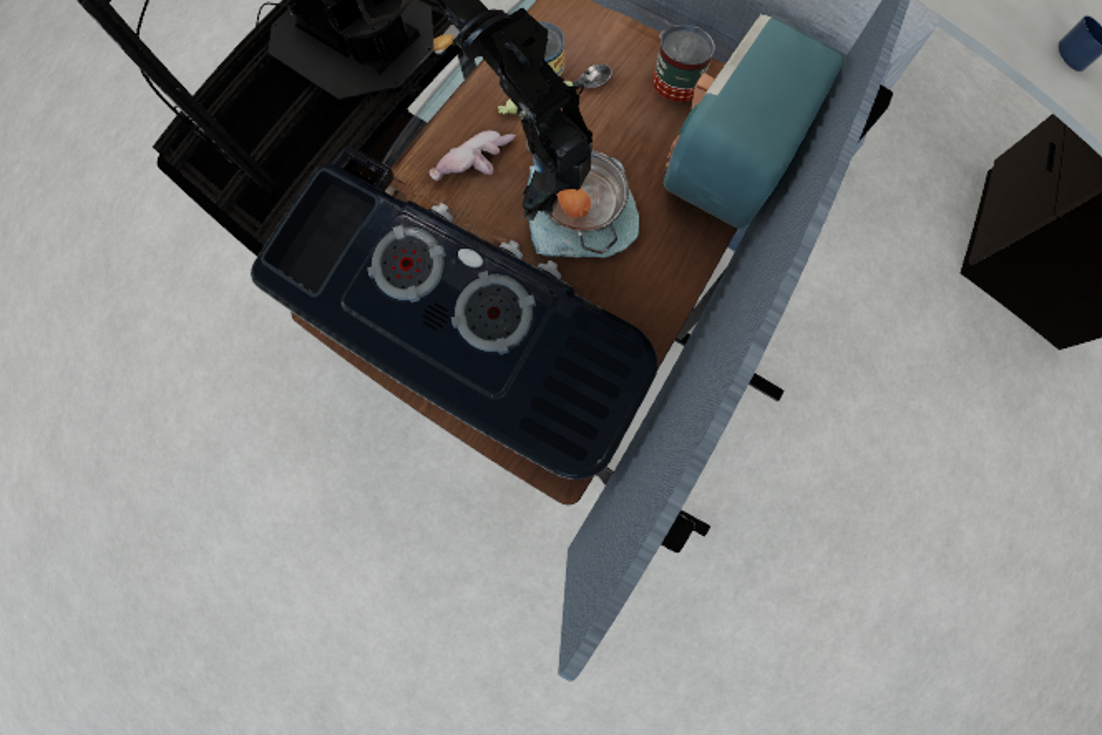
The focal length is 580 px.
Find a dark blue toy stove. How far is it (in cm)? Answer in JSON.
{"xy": [503, 380], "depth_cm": 56.7}
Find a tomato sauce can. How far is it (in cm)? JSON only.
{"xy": [679, 75], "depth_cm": 65.4}
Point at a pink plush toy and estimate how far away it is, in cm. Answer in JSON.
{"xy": [460, 163], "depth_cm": 65.1}
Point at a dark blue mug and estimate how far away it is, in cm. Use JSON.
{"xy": [1091, 48], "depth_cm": 74.5}
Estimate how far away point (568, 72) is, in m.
0.713
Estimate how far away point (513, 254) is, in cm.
61.3
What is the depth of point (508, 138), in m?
0.674
